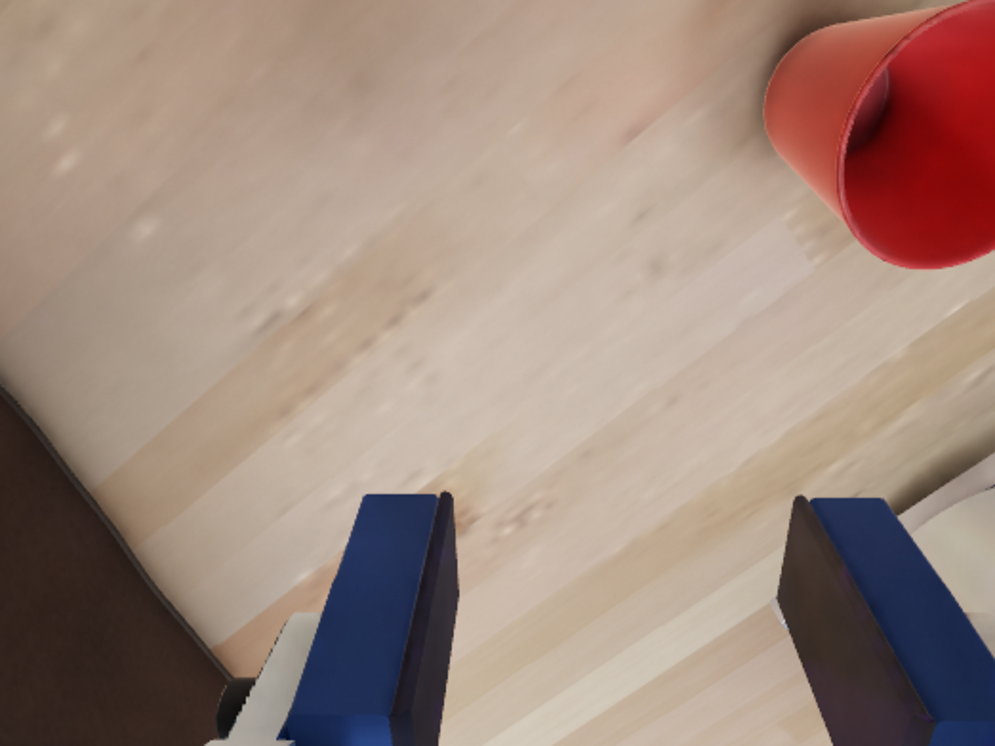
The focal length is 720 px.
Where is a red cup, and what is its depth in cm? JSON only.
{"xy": [870, 117], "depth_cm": 28.3}
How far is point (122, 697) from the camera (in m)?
0.291
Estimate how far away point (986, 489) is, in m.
0.371
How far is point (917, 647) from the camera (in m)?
0.072
